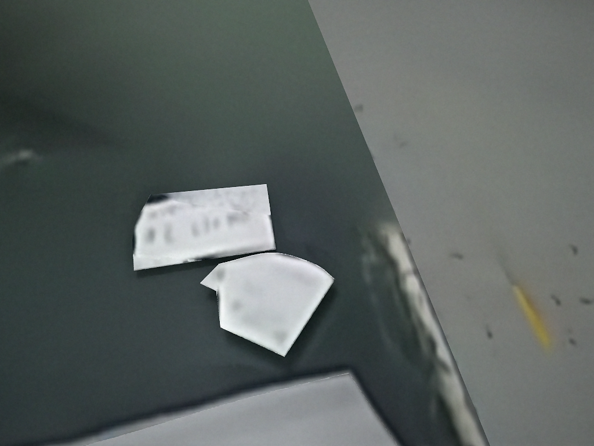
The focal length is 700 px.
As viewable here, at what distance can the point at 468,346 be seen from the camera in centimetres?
123.1

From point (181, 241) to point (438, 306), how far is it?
104.0cm

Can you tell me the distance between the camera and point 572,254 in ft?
4.62

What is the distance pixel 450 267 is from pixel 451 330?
0.15m

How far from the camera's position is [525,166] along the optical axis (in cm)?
160.0

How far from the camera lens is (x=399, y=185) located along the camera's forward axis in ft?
5.02

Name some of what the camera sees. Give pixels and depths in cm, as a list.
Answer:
- white paper note (203, 232): 31.6 cm

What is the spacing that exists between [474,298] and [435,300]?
7.6 centimetres

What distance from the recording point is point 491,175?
1571mm

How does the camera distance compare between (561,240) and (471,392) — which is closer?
(471,392)

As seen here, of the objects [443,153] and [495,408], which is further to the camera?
[443,153]

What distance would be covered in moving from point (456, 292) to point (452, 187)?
0.30 metres

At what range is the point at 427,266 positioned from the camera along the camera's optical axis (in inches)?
53.69

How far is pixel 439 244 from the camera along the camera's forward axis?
140.8 cm

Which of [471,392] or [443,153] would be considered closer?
[471,392]

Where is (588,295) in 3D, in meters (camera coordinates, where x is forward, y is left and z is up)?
(1.330, -0.553, -0.138)

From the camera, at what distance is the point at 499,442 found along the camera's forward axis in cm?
110.2

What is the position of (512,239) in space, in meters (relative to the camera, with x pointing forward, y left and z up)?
(1.429, -0.439, -0.034)
